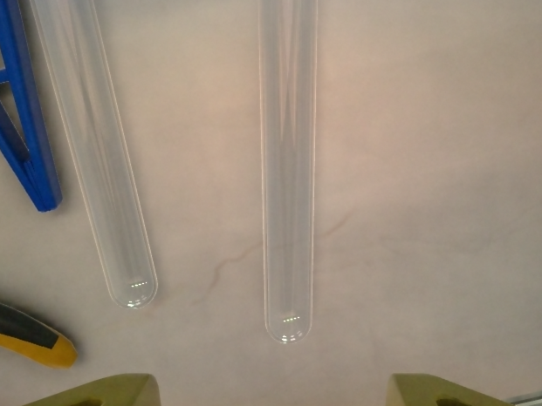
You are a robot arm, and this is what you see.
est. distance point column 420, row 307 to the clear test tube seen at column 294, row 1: 0.095 metres
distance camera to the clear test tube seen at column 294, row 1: 0.141 metres
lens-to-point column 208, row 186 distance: 0.175 metres
